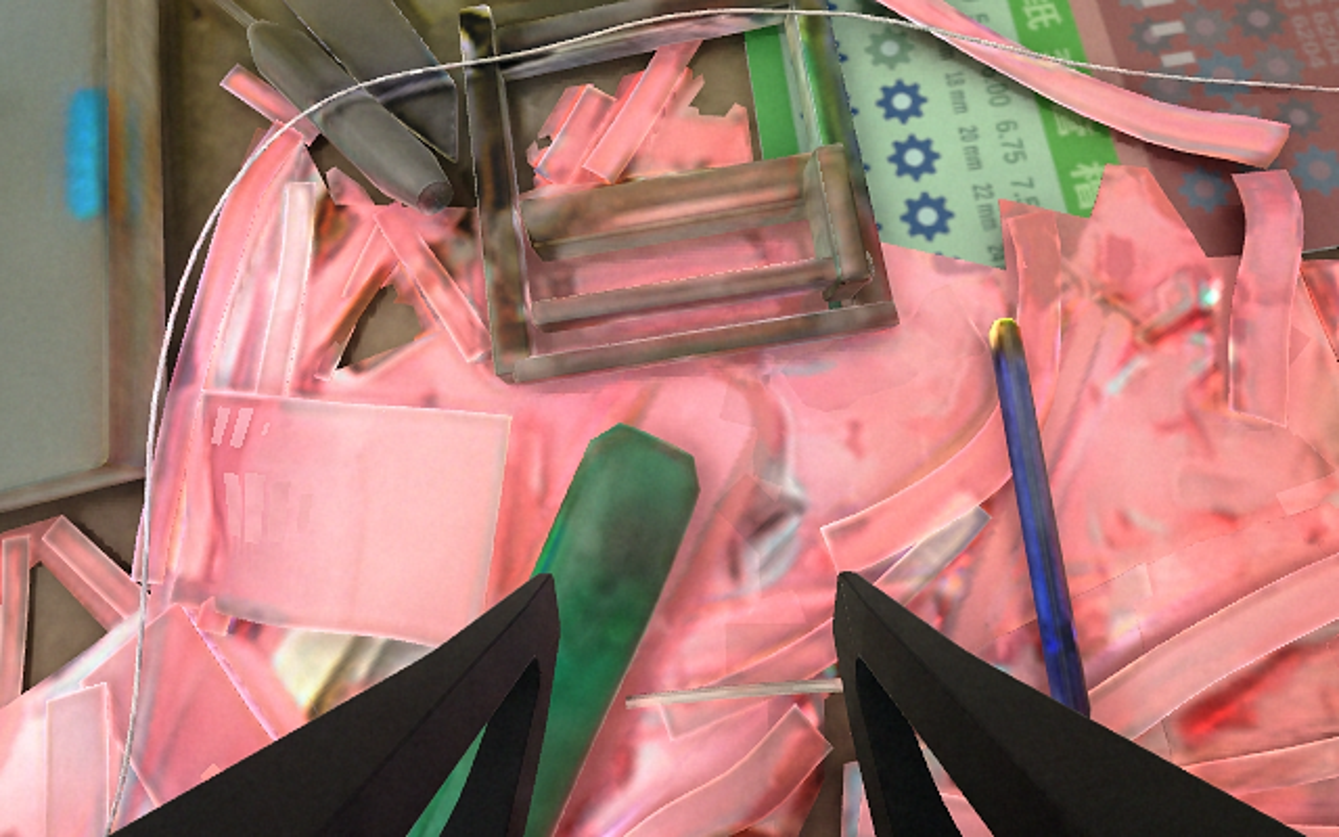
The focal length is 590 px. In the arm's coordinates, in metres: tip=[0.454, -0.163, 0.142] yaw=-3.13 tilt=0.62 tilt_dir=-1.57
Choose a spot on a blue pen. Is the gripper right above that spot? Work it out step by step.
Blue pen: pixel (1070, 695)
Going straight down, the gripper lands at: (694, 577)
Error right in the image ≈ 0.096 m
Error up in the image ≈ -0.030 m
Image right, in the arm's axes = (cos(yaw), sin(yaw)) = (cos(-3.13), sin(-3.13)) = (-1.000, -0.012)
Image up, in the arm's axes = (-sin(yaw), cos(yaw)) = (0.012, -1.000)
Move = error right × image right + error up × image up = 0.096 × (-1.000, -0.012) + (-0.030) × (0.012, -1.000) = (-0.096, 0.029) m
New position = tip + move = (0.454, -0.163) + (-0.096, 0.029) = (0.358, -0.134) m
Length of the move = √((-0.096)² + 0.029²) = 0.100 m
Lined up (within 0.02 m)? 0.100 ≥ 0.02, so no
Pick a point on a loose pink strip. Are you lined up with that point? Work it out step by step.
Loose pink strip: pixel (1216, 134)
Going straight down, the gripper lands at: (694, 577)
Error right in the image ≈ 0.164 m
Error up in the image ≈ 0.131 m
Image right, in the arm's axes = (cos(yaw), sin(yaw)) = (cos(-3.13), sin(-3.13)) = (-1.000, -0.012)
Image up, in the arm's axes = (-sin(yaw), cos(yaw)) = (0.012, -1.000)
Move = error right × image right + error up × image up = 0.164 × (-1.000, -0.012) + 0.131 × (0.012, -1.000) = (-0.162, -0.133) m
New position = tip + move = (0.454, -0.163) + (-0.162, -0.133) = (0.292, -0.296) m
Length of the move = √((-0.162)² + (-0.133)²) = 0.210 m
Lined up (within 0.02 m)? 0.210 ≥ 0.02, so no
